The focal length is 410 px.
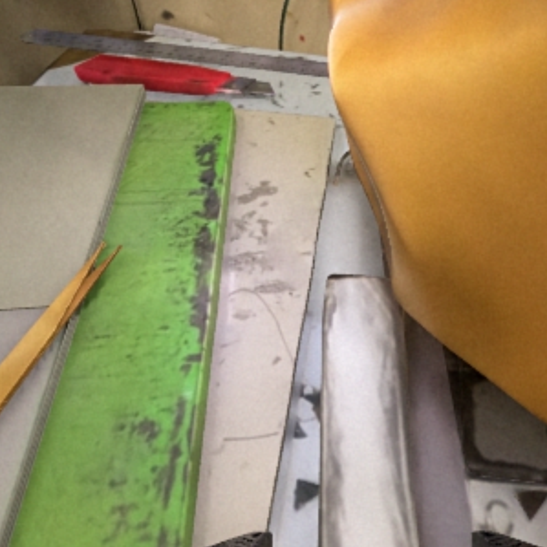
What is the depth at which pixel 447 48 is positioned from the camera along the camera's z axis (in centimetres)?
8.9

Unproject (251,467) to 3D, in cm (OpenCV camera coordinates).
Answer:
(-0.5, 8.9, 20.0)

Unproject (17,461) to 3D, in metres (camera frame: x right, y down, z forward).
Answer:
(-0.097, 0.075, 0.197)

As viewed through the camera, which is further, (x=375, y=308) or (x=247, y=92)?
(x=247, y=92)

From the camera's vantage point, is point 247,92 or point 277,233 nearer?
point 277,233

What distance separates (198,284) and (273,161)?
123 millimetres

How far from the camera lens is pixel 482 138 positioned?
0.084 meters

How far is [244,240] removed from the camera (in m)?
0.274

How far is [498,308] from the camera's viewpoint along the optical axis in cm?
10.0

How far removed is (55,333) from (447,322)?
0.602 ft

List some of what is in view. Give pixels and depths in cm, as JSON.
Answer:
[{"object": "red utility knife", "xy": [183, 85], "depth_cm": 37.4}, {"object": "silver metal ruler", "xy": [44, 33], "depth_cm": 45.5}]

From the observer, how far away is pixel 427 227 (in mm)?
103

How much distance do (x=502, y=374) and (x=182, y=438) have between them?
0.142 m

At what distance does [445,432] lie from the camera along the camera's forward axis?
0.656 ft

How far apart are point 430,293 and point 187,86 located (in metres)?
0.328

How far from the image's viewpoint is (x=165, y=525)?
0.180 m

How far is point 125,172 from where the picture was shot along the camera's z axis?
0.297 m
